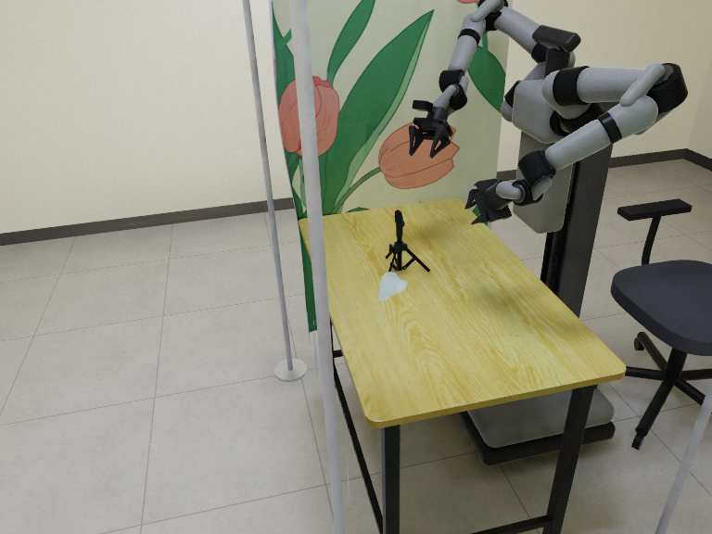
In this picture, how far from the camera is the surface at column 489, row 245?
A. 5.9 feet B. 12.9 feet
A

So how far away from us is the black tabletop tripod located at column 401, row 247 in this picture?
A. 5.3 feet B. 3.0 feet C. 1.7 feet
A

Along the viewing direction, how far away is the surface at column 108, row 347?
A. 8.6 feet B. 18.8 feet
A

